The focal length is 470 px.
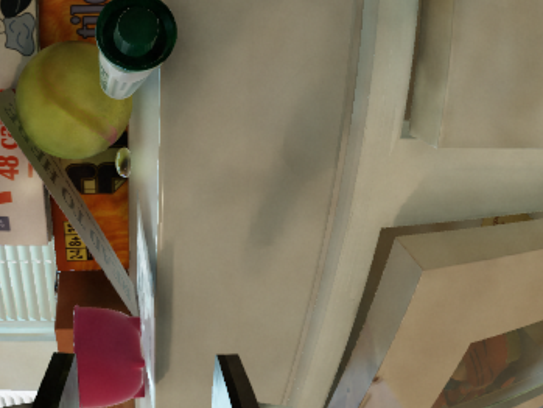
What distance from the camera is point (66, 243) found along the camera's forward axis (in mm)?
297

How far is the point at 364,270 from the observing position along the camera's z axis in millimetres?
227

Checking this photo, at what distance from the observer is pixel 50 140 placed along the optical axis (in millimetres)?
205

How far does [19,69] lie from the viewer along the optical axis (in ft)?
0.75

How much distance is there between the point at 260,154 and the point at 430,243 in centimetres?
10.2

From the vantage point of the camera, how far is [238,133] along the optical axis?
14.4 cm

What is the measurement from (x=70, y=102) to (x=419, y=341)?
0.20 meters

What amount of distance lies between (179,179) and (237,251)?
0.04 metres

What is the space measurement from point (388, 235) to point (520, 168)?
45.9 centimetres

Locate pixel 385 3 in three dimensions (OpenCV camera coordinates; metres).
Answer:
(0.048, -0.076, 0.171)

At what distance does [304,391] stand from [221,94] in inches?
7.43

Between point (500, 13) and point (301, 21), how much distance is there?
0.09 m

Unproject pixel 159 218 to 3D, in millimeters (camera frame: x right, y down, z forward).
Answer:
(-36, 5, 148)

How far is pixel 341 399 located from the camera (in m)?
0.25

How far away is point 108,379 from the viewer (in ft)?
0.68

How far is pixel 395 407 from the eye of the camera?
248mm

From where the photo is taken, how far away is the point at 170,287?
161mm

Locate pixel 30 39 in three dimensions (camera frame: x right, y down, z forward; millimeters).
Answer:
(-131, -92, 224)
